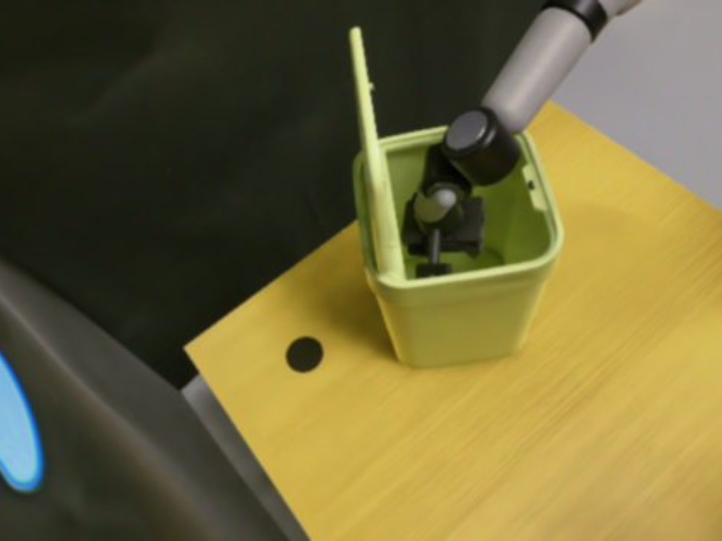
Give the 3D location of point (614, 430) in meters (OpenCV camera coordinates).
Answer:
(0.340, 0.215, 0.770)

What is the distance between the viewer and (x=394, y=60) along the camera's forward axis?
1.485 metres

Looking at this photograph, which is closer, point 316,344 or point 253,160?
point 316,344

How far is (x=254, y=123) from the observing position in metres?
1.286

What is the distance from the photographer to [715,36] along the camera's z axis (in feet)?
6.871

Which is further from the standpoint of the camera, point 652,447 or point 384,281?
point 652,447

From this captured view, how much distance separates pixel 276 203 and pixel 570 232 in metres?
0.815

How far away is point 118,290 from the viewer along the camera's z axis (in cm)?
124.1

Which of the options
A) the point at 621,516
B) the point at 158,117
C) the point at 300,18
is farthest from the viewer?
the point at 300,18

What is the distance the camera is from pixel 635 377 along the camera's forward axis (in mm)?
800

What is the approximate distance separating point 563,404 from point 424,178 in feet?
1.297

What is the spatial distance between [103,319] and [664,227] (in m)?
1.119

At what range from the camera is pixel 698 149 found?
1.865 metres

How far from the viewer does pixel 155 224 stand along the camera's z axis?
123.2cm

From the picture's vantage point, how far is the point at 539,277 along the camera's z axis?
61.0 centimetres

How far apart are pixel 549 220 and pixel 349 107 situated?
3.147ft

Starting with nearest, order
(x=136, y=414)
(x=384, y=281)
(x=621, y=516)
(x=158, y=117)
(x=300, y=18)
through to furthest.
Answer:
(x=384, y=281)
(x=621, y=516)
(x=136, y=414)
(x=158, y=117)
(x=300, y=18)

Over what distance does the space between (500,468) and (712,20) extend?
7.002ft

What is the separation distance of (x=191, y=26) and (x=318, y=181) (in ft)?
1.982

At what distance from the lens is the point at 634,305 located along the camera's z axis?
2.796 ft

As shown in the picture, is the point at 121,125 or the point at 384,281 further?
the point at 121,125

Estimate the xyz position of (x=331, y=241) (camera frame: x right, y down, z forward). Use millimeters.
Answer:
(-51, -51, 985)

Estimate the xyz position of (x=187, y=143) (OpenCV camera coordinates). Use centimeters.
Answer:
(-36.2, -26.5, 118.3)
